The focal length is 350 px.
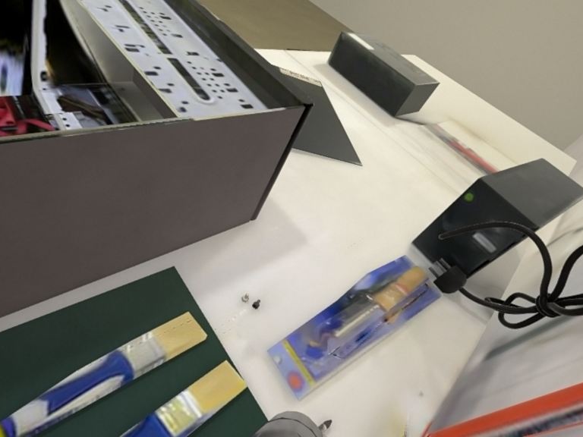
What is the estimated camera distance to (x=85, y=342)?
27.8 cm

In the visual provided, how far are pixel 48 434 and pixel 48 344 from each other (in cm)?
6.6

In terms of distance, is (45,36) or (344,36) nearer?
(45,36)

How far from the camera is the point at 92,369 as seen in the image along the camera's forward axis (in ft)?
0.853

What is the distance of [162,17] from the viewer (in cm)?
39.5

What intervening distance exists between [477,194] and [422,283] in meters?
0.137

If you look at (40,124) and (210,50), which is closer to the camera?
(40,124)

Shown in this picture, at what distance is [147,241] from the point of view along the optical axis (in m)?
0.328

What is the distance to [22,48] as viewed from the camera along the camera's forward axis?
348 millimetres

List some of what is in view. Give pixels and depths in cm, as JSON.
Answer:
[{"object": "blue handled paint brush", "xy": [127, 359], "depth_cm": 27.5}, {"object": "packaged soldering iron", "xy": [388, 306], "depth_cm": 42.8}, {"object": "black power cord", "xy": [546, 257], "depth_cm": 41.7}]

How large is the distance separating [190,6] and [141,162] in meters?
0.272

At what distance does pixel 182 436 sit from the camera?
258mm

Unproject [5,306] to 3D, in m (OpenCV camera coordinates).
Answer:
(-0.228, 0.070, 0.258)

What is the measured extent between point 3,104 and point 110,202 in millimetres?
194

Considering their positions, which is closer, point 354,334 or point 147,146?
point 147,146

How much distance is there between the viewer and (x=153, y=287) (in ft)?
1.102

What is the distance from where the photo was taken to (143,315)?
314 mm

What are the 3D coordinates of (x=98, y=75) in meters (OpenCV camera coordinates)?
(-0.298, -0.221, 0.512)
